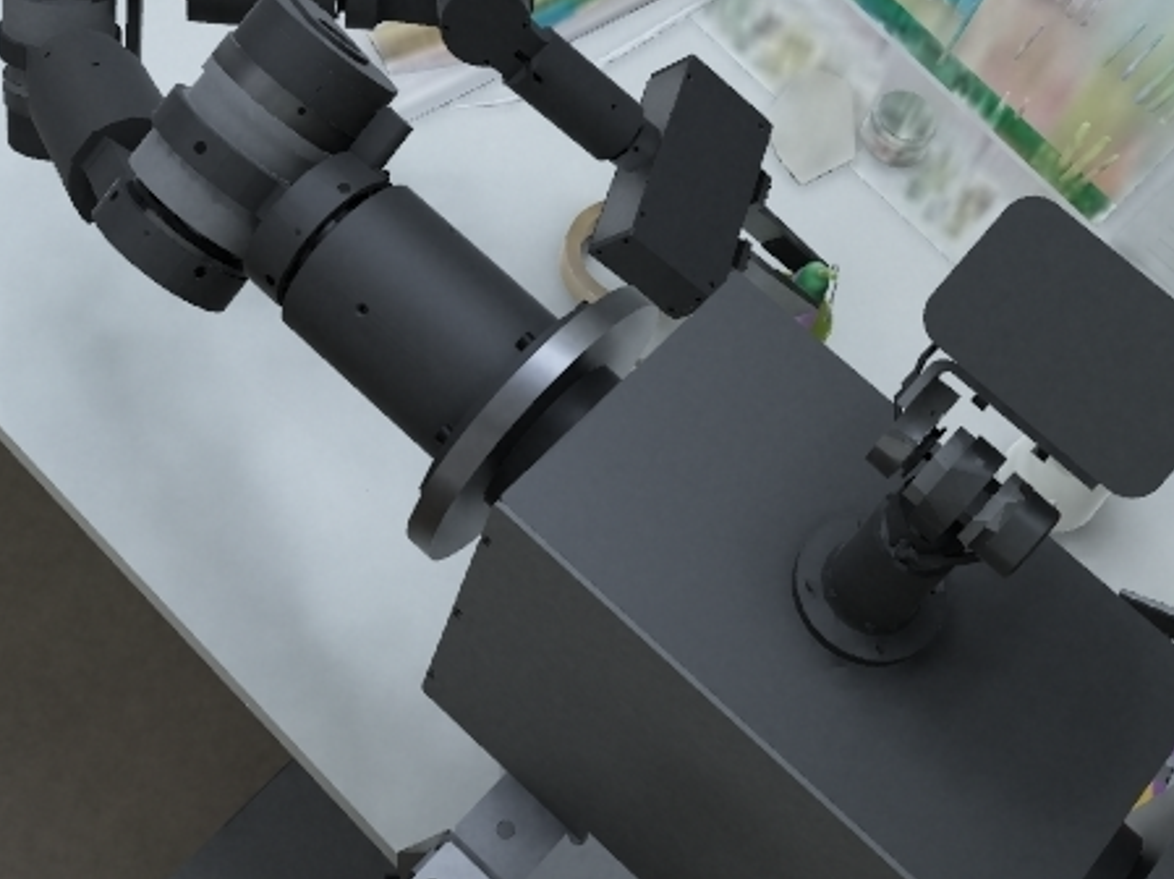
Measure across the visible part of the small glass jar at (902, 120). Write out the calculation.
Actual size ≈ 6.3 cm
Opposite edges: (880, 161), (918, 94)
Size in pixels = √((918 - 880)² + (161 - 94)²) = 77 px
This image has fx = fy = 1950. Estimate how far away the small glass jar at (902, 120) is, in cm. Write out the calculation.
Distance from the camera = focal length × actual size / size in pixels = 1950 × 6.3 / 77 = 159.5 cm
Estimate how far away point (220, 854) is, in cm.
162.1
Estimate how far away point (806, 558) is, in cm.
84.4
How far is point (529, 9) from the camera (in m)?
1.23
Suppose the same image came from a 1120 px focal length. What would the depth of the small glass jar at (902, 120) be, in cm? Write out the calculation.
Distance from the camera = focal length × actual size / size in pixels = 1120 × 6.3 / 77 = 91.6 cm
